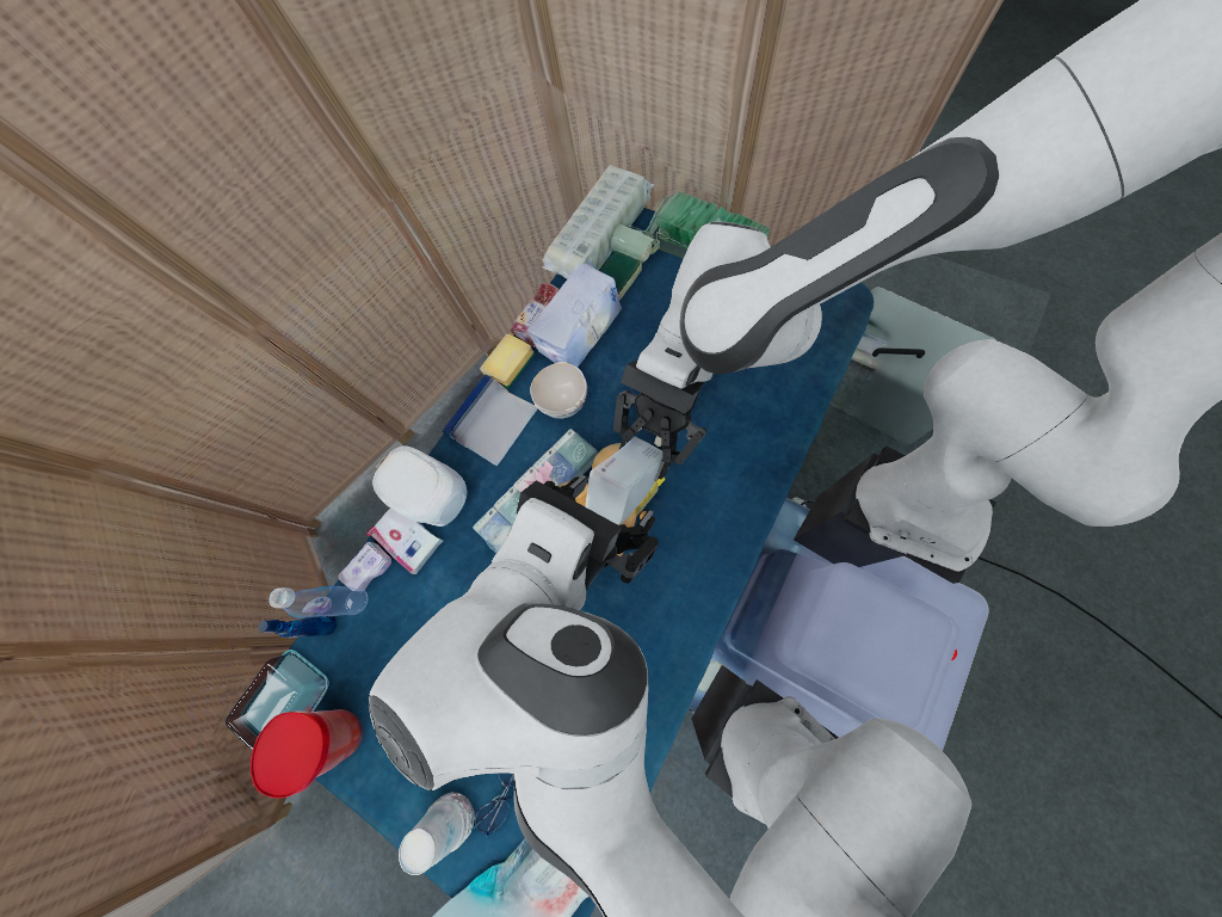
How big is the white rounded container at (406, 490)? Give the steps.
Actual span ≈ 17.5 cm
Opposite edges: (377, 464), (460, 510)
Span in the image = √((460 - 377)² + (510 - 464)²) = 95 px
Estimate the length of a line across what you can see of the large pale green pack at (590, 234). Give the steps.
Actual span ≈ 31.1 cm
Opposite edges: (561, 275), (636, 174)
Span in the image = √((636 - 561)² + (275 - 174)²) = 126 px
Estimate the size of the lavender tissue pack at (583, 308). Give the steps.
Actual span ≈ 22.3 cm
Opposite edges: (545, 356), (609, 276)
Span in the image = √((609 - 545)² + (356 - 276)²) = 102 px
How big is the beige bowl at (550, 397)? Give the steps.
Actual span ≈ 11.8 cm
Opposite edges: (533, 401), (584, 376)
Span in the image = √((584 - 533)² + (401 - 376)²) = 57 px
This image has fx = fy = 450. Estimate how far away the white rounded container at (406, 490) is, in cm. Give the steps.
Distance = focal length × actual span / span in the image = 450 × 17.5 / 95 = 82.9 cm
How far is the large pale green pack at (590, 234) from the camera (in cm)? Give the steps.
Distance = focal length × actual span / span in the image = 450 × 31.1 / 126 = 111.1 cm
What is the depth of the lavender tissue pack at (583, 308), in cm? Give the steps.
Distance = focal length × actual span / span in the image = 450 × 22.3 / 102 = 98.4 cm
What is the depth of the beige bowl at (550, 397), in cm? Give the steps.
Distance = focal length × actual span / span in the image = 450 × 11.8 / 57 = 93.2 cm
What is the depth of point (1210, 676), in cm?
132.6
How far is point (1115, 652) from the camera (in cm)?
136.9
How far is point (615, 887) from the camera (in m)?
0.28
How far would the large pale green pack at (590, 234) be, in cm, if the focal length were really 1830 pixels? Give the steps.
Distance = focal length × actual span / span in the image = 1830 × 31.1 / 126 = 451.7 cm
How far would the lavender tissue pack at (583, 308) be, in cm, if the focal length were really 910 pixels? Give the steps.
Distance = focal length × actual span / span in the image = 910 × 22.3 / 102 = 199.0 cm
